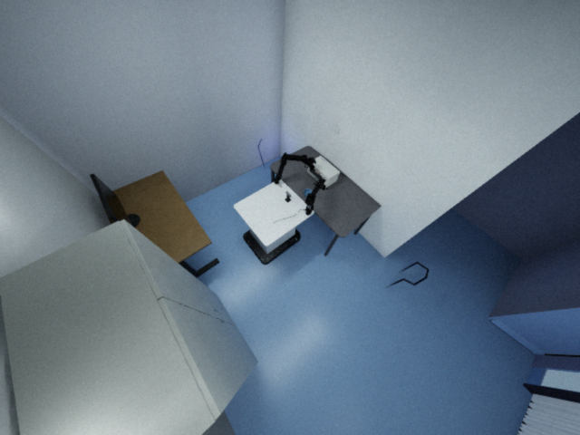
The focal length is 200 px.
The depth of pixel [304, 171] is 2.75 meters.
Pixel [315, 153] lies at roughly 2.96 meters from the camera.
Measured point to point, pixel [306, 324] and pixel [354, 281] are 0.87 meters apart.
